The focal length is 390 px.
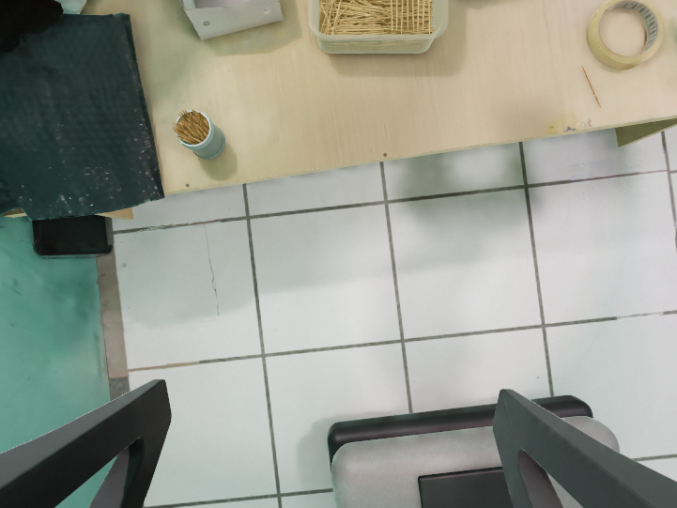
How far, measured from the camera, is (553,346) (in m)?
0.819

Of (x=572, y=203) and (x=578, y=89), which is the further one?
(x=572, y=203)

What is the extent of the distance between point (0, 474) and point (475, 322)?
838 mm

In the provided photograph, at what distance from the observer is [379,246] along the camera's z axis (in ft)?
2.703

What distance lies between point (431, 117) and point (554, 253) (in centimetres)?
46.3

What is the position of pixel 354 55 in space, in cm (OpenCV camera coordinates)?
(2.2, -27.2, 54.2)

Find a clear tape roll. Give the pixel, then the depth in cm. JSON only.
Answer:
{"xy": [626, 62], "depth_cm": 52.2}

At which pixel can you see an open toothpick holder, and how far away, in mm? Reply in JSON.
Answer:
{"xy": [216, 143], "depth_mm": 514}

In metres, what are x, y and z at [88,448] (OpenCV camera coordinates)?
(-0.047, 0.037, 0.074)

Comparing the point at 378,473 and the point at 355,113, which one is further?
the point at 378,473

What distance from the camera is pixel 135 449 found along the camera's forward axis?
94 mm

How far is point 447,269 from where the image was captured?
82.2 cm

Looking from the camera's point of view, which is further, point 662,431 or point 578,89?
point 662,431

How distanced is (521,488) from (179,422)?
2.860 feet

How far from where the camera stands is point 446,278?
82.2cm

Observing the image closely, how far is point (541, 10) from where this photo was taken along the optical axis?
0.541 meters

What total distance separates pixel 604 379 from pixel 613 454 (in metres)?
0.923

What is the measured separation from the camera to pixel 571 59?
540 mm

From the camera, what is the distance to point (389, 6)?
522 mm
